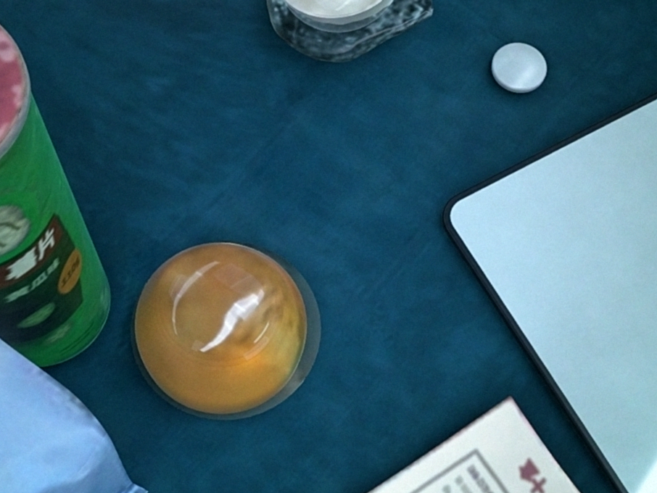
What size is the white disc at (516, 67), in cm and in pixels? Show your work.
Actual size ≈ 3.0 cm
Endpoints: (491, 67), (546, 67)
Size in the image = 546 - 491 = 55 px
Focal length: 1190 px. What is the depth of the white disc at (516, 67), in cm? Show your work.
Distance from the camera = focal length × actual size / size in the image = 1190 × 3.0 / 55 = 64.9 cm
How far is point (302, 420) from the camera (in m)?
0.57
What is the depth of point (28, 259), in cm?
46.9
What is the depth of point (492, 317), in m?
0.60
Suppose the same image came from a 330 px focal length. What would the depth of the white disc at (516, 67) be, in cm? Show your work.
Distance from the camera = focal length × actual size / size in the image = 330 × 3.0 / 55 = 18.0 cm
